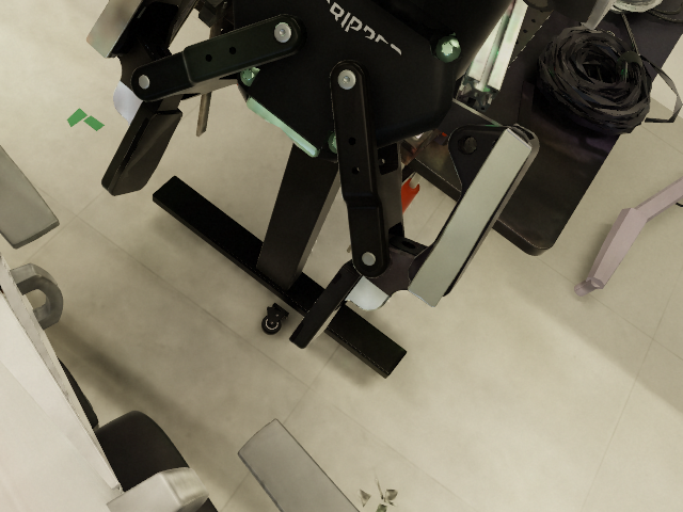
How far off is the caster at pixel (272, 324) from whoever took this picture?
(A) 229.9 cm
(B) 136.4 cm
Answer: (B) 136.4 cm
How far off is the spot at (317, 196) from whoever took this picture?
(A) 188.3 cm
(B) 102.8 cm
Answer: (B) 102.8 cm
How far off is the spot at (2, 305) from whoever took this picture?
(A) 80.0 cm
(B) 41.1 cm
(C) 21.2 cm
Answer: (B) 41.1 cm
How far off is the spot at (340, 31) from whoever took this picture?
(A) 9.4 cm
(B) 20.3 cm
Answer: (B) 20.3 cm
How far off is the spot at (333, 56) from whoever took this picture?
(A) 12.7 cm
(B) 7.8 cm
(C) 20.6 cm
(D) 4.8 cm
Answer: (C) 20.6 cm
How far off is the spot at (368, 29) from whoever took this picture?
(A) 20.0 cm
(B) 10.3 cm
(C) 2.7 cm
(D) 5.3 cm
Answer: (A) 20.0 cm
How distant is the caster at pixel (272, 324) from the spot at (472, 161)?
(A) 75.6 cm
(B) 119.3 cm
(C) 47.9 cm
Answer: (B) 119.3 cm
